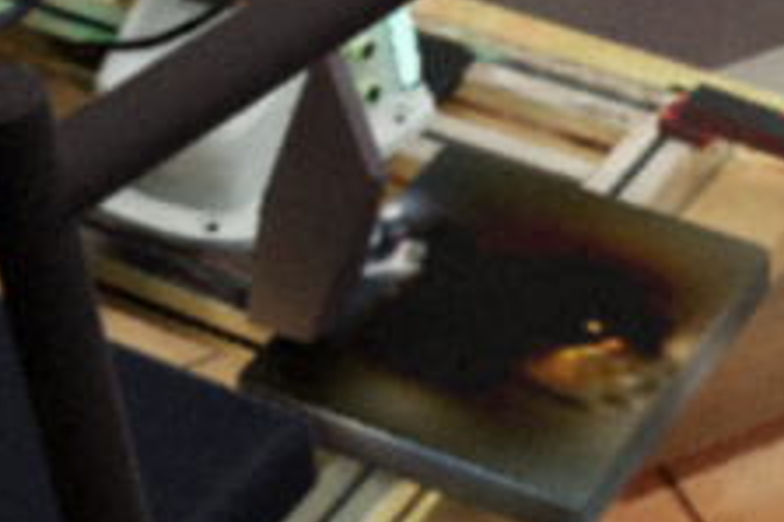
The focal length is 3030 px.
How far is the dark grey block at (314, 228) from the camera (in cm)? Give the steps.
Actual size ≈ 13.2 cm
Endpoints: (286, 336), (353, 80)
Apparent size = √((353 - 286)² + (336 - 80)²) = 265 px
Distance from the camera = focal length × actual size / apparent size = 3030 × 13.2 / 265 = 150.9 cm
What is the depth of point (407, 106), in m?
1.719
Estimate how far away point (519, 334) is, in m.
1.536
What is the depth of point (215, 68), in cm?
105.8
